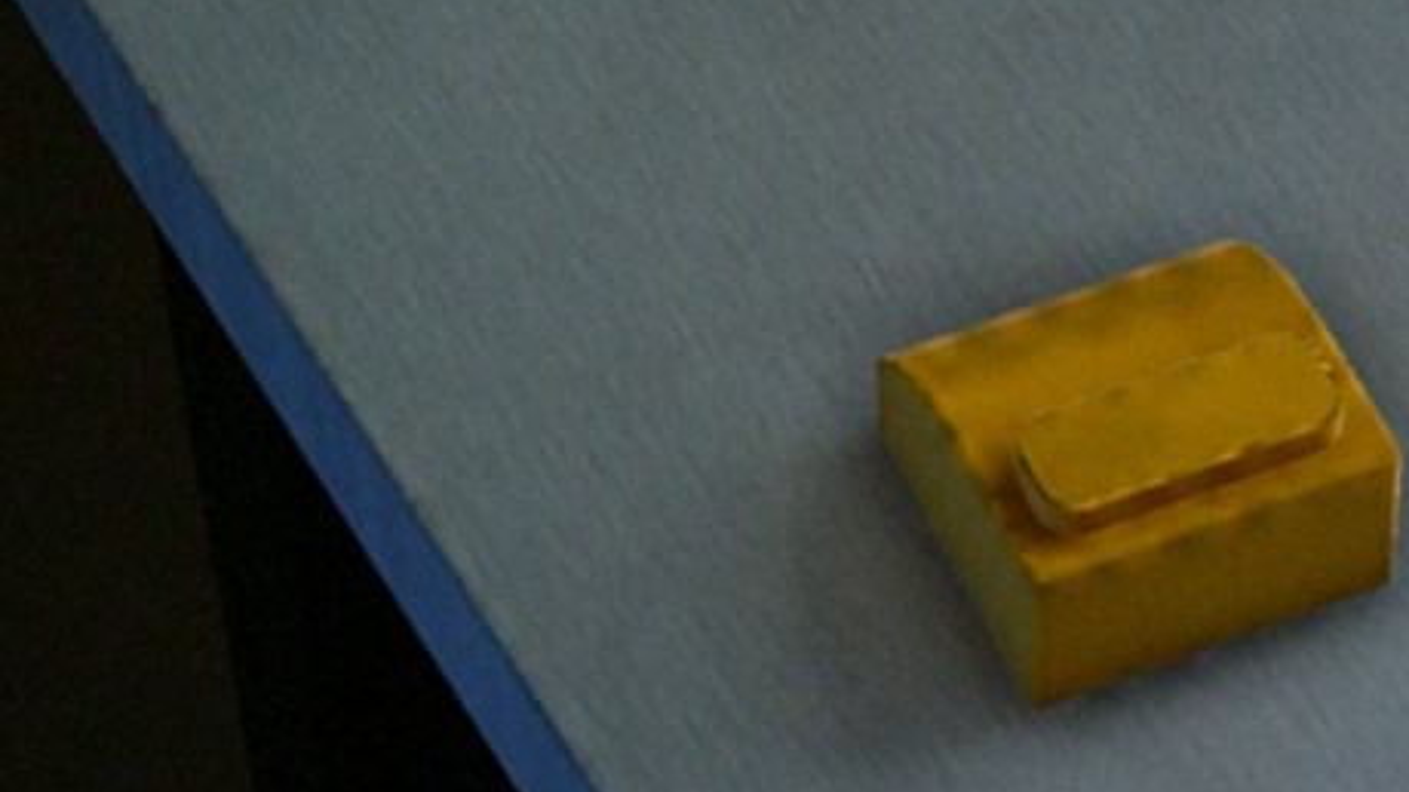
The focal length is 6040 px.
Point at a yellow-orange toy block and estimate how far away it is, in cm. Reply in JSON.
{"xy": [1235, 508], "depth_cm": 45.5}
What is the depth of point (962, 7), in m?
0.51
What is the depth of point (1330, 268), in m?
0.49
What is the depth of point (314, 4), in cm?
51.0
